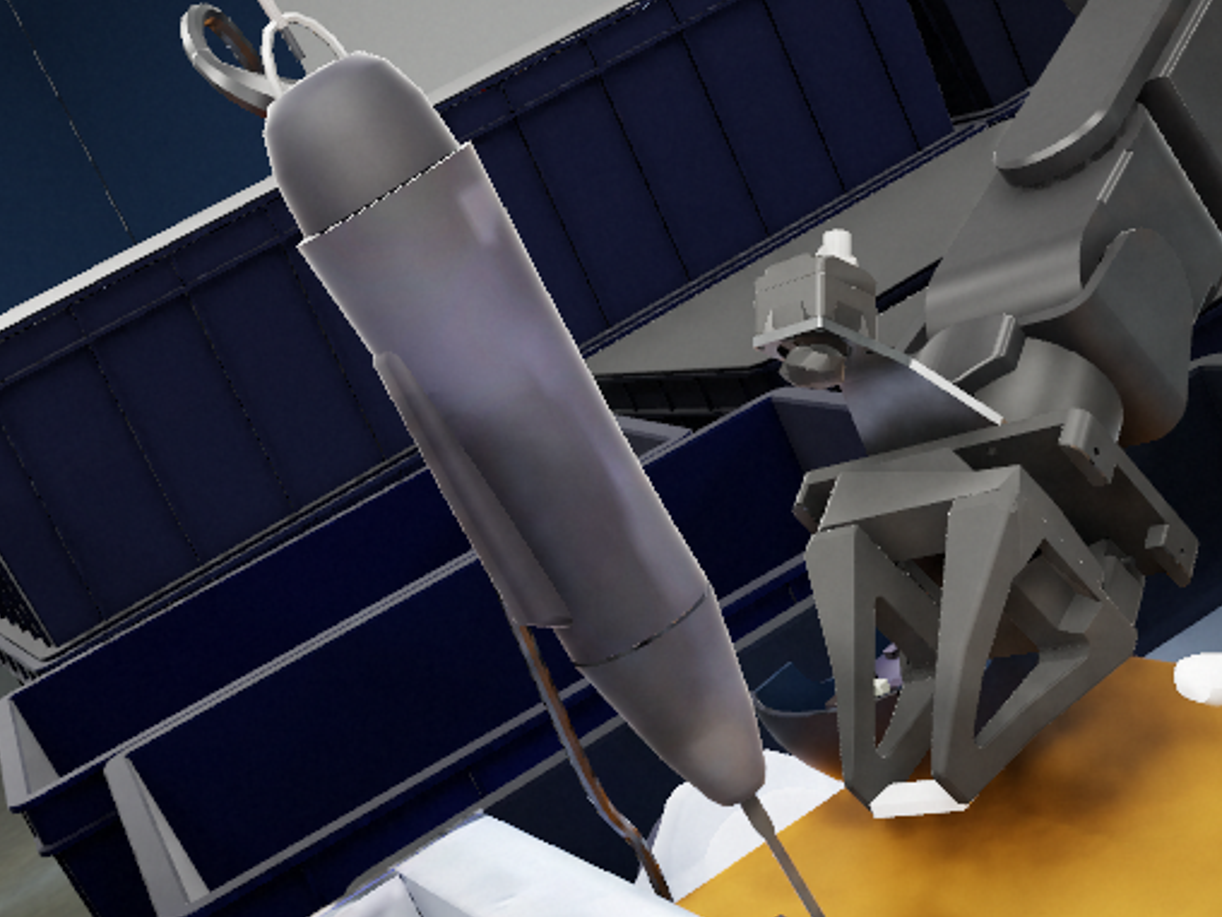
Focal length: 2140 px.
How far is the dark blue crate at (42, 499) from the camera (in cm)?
230.1
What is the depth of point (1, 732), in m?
2.011
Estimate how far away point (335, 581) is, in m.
2.215
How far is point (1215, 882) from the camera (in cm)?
59.3
